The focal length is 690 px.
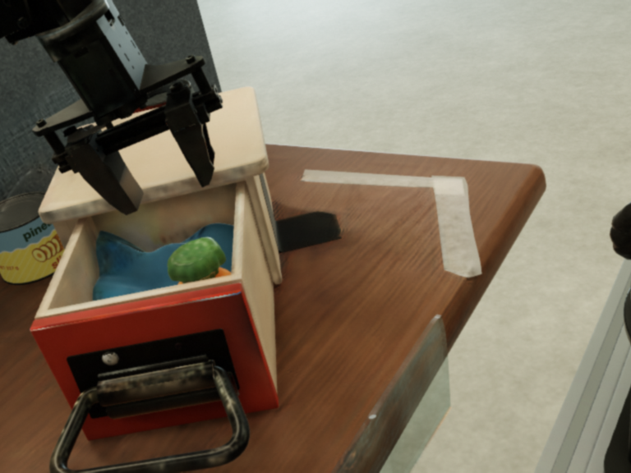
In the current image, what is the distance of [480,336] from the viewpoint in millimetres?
1360

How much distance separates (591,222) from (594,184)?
174 millimetres

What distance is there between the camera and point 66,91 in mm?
625

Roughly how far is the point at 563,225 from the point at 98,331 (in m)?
1.449

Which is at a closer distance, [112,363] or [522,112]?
[112,363]

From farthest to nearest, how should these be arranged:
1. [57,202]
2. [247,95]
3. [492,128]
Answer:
[492,128] → [247,95] → [57,202]

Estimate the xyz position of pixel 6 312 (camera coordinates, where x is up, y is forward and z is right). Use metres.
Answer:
(-0.059, 0.518, -0.239)

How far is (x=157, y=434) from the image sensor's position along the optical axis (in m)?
0.381

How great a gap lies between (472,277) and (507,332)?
3.136 ft

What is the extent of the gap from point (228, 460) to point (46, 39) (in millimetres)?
215

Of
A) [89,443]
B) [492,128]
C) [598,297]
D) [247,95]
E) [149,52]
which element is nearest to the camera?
[89,443]

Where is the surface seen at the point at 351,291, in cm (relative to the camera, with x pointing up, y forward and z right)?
(-3.7, 45.9, 2.4)

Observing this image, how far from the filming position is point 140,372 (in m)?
0.355

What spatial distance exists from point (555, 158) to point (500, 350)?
77.4 centimetres

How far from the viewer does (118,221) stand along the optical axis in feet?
1.474

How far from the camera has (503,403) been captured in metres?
1.208

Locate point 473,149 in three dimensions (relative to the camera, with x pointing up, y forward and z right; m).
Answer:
(0.251, 2.023, 0.457)

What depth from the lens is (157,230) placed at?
0.455 metres

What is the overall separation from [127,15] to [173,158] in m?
0.295

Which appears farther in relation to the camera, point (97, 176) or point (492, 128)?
point (492, 128)

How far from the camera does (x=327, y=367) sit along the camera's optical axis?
0.402 m

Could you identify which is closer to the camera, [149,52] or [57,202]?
[57,202]

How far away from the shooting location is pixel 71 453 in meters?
0.380
